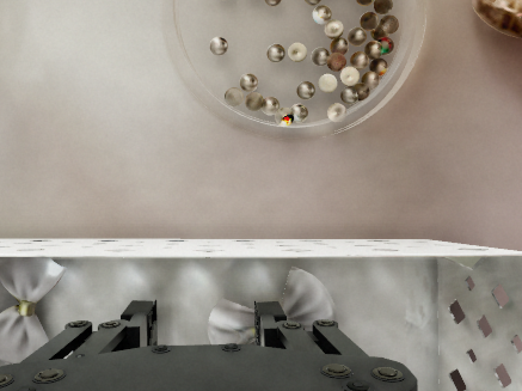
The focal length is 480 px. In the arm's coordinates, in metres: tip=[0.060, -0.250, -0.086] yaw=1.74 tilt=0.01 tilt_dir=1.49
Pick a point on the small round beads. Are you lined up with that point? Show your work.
Small round beads: pixel (386, 44)
Going straight down, the gripper lands at: (206, 315)
Offset right in the picture ≈ 0.066 m
Offset up in the picture ≈ 0.099 m
Picture right, in the arm's axes = (cos(yaw), sin(yaw)) = (cos(1.74), sin(1.74)) = (-0.168, 0.986)
Picture up, in the arm's axes = (-sin(yaw), cos(yaw)) = (-0.986, -0.168)
Move = offset right × picture right + offset up × picture up = 0.066 × (-0.168, 0.986) + 0.099 × (-0.986, -0.168) = (-0.109, 0.048) m
Goal = tip + move = (0.060, -0.250) + (-0.109, 0.048) = (-0.049, -0.202) m
Distance to move = √((-0.109)² + 0.048²) = 0.119 m
Lined up (within 0.02 m)? 0.119 ≥ 0.02, so no
